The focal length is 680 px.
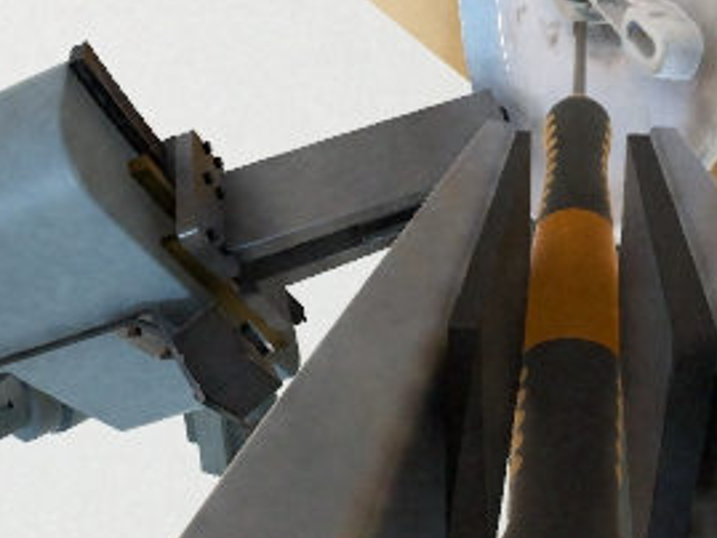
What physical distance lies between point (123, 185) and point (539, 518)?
14.2cm

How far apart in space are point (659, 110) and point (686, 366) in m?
0.111

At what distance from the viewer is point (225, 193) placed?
0.207 meters

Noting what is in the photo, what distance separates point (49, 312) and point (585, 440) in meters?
0.169

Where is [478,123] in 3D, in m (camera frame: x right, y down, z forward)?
(0.035, -0.043, 0.196)

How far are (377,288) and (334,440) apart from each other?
1.6 centimetres

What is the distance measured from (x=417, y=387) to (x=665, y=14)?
0.112 m

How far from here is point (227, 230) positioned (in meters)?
0.202

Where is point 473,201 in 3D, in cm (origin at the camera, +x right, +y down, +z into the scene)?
(1.1, -0.6, 6.2)

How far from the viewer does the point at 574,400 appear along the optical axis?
77 millimetres

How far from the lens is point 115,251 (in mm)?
177

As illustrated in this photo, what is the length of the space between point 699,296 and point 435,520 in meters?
0.024

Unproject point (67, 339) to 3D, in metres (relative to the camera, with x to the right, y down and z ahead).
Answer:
(-0.090, 0.024, 0.199)

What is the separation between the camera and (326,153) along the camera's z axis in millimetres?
206

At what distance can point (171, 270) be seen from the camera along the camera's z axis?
0.626ft

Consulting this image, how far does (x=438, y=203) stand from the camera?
0.062 meters

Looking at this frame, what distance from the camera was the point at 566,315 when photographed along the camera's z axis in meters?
0.086

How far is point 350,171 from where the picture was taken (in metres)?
0.200
